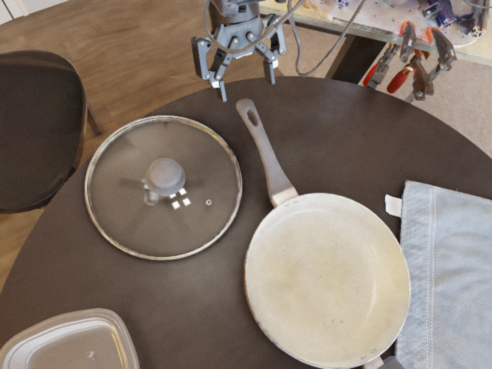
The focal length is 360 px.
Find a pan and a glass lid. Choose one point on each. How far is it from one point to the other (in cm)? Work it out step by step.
Pan: pixel (340, 307), depth ≈ 61.4 cm
Glass lid: pixel (180, 170), depth ≈ 60.2 cm
Difference across the image ≈ 35.4 cm
Depth difference = 61.4 − 60.2 = 1.2 cm
Total distance = √(difference across the image² + depth difference²) = √(35.4² + 1.2²) = 35.4 cm
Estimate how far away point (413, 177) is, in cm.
73.2
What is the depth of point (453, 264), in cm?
66.8
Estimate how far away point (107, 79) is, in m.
1.56
